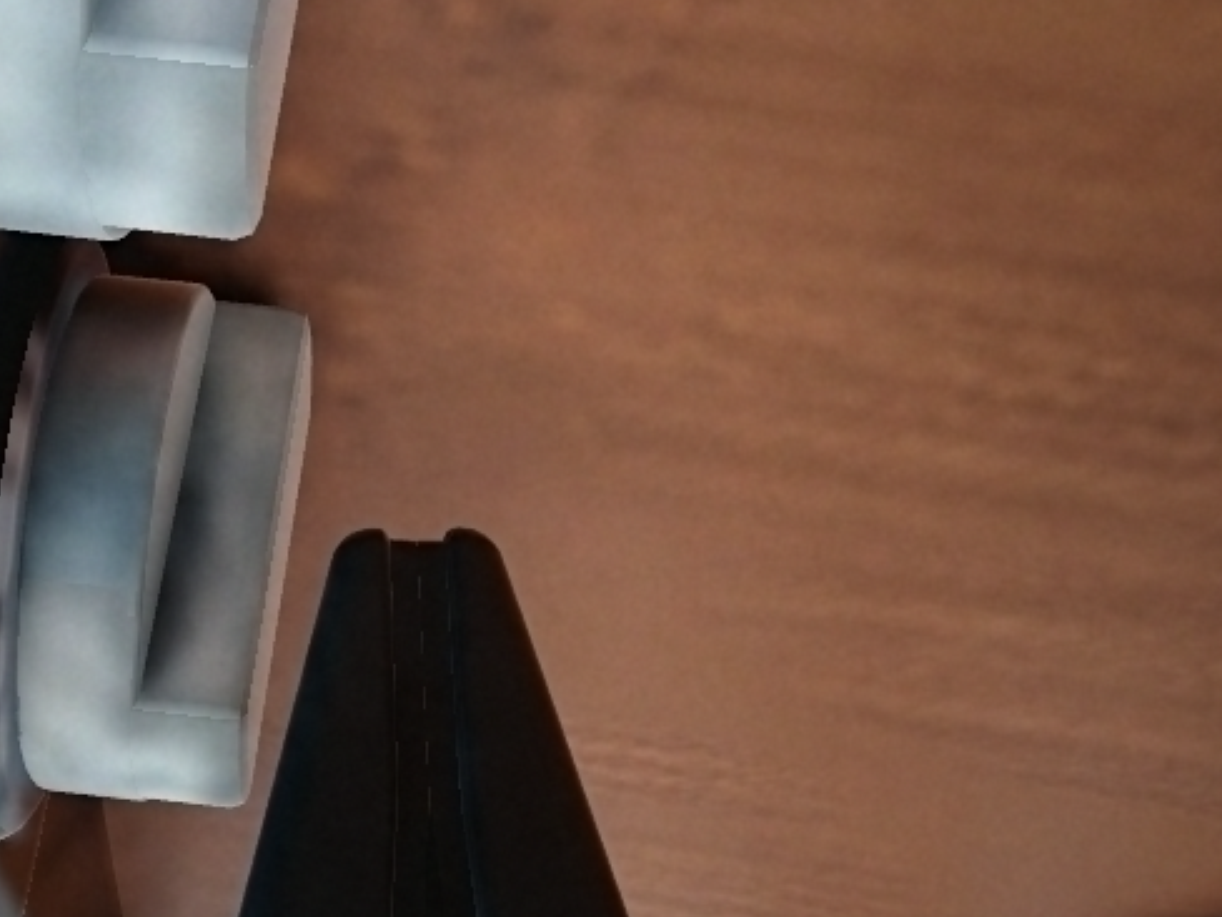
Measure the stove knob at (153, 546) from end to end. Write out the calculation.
Actual size ≈ 2.7 cm
Opposite edges: (114, 796), (195, 283)
Apparent size = √((195 − 114)² + (796 − 283)²) = 519 px
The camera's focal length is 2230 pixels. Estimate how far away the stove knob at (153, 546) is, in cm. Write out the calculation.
Depth = focal length × actual size ÷ apparent size = 2230 × 2.7 ÷ 519 = 11.6 cm
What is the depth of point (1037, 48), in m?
0.108
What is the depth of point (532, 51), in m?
0.112
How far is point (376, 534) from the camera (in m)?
0.084
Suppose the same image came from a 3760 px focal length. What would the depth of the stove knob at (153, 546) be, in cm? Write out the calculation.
Depth = focal length × actual size ÷ apparent size = 3760 × 2.7 ÷ 519 = 19.6 cm
